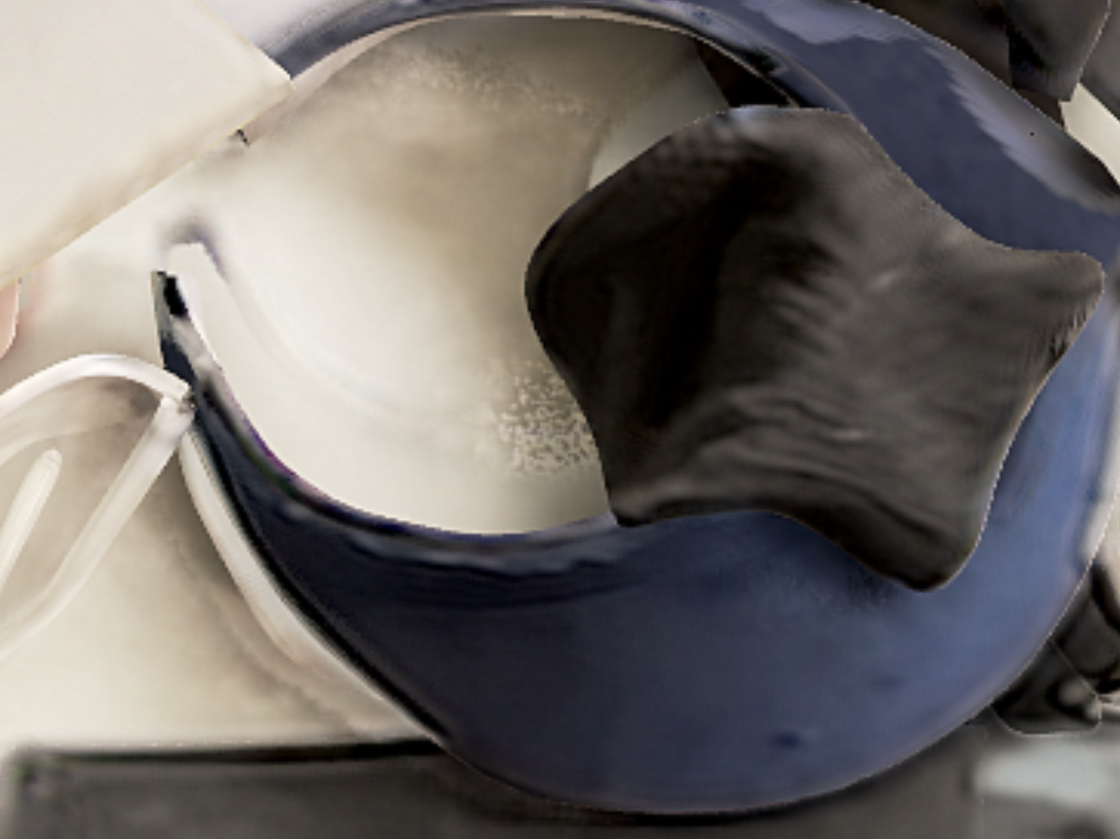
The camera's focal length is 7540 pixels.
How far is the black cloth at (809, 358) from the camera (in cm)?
170.0
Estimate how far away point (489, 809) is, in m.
1.73
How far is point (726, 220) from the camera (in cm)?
170.1
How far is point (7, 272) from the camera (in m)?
1.66
